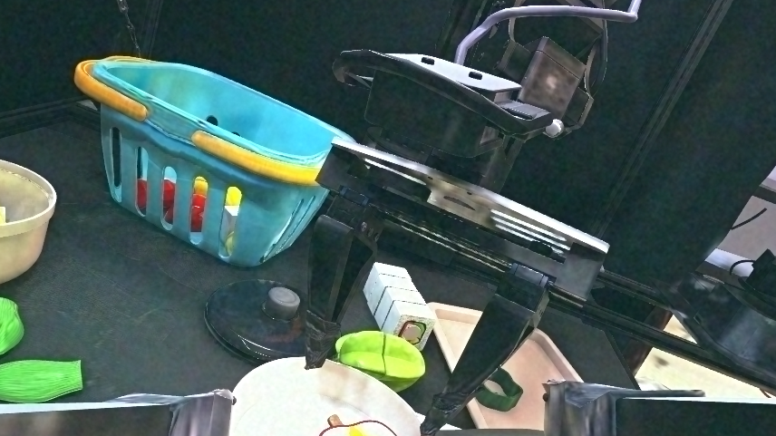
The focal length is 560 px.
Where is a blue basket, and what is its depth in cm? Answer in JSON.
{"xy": [266, 156], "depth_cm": 45.0}
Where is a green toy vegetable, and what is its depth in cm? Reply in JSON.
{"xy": [403, 363], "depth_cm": 42.9}
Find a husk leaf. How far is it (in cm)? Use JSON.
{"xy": [51, 374], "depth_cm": 33.0}
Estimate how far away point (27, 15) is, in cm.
60.9
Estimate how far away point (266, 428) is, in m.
0.311
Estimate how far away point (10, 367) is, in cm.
32.3
